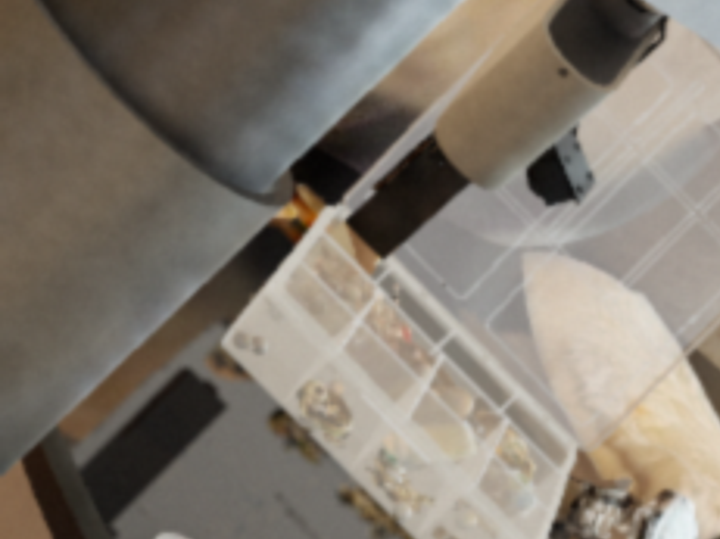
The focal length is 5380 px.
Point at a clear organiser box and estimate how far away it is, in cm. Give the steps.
Location: (394, 387)
Opposite edges: (277, 269), (546, 538)
Size in the image = √((546 - 277)² + (538 - 269)²) = 380 px
True size ≈ 18.9 cm
Distance = focal length · true size / size in the image = 5380 · 18.9 / 380 = 267.6 cm
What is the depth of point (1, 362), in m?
2.067
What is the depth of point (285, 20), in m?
2.029
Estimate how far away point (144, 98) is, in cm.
203.5
